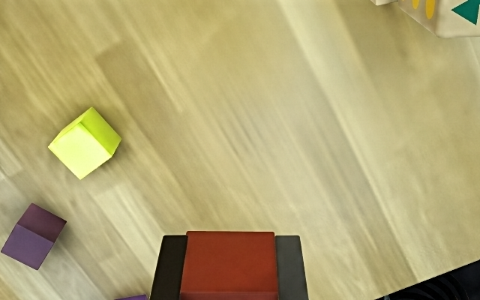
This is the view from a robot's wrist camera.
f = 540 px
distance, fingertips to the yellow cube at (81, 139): 17.3 centimetres
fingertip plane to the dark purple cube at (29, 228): 14.8 centimetres
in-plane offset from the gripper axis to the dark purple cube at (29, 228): Left: 12.6 centimetres, down: 9.1 centimetres
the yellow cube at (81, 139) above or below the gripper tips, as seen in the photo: Above
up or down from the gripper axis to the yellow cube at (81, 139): Down
